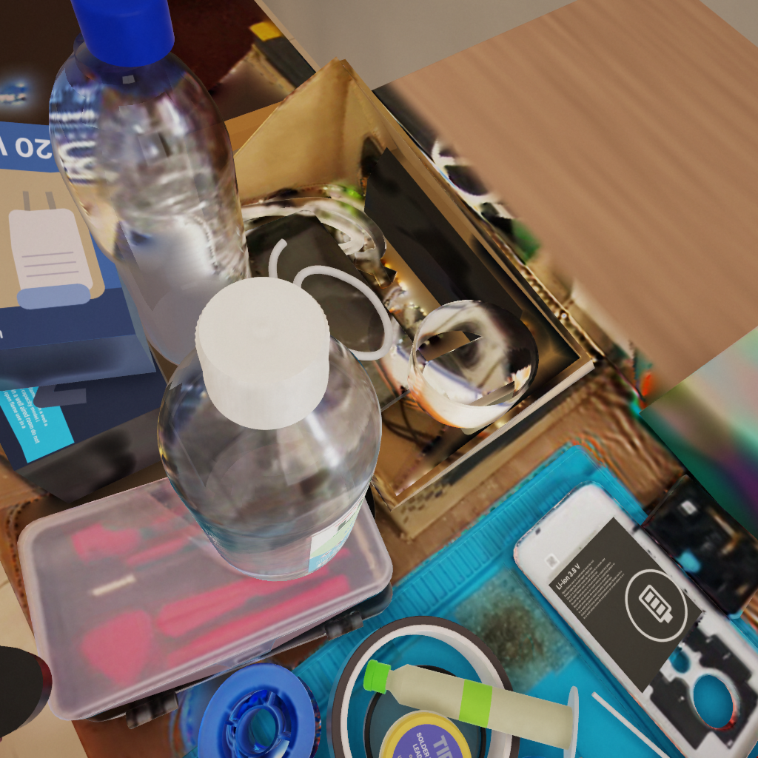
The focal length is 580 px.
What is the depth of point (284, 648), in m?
0.287
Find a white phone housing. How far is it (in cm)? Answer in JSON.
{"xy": [601, 546], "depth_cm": 33.9}
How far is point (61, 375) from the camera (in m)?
0.279
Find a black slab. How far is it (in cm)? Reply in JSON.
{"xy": [413, 221], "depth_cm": 39.2}
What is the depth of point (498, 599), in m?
0.330
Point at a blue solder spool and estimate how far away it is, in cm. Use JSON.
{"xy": [223, 728], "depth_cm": 26.5}
